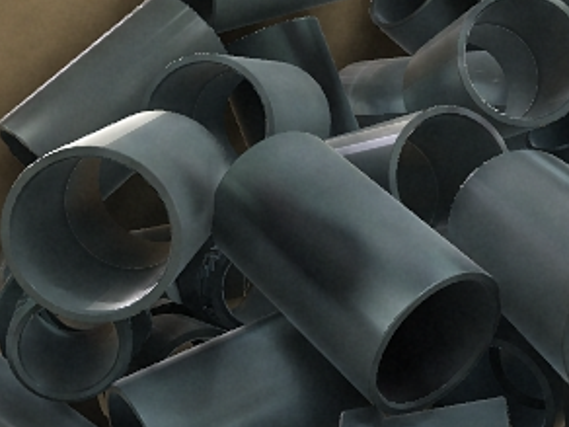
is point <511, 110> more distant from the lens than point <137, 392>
Yes.

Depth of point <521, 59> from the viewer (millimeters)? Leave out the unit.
245

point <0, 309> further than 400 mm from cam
No.

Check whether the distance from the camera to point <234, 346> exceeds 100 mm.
Yes.

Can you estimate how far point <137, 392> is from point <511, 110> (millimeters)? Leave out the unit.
116

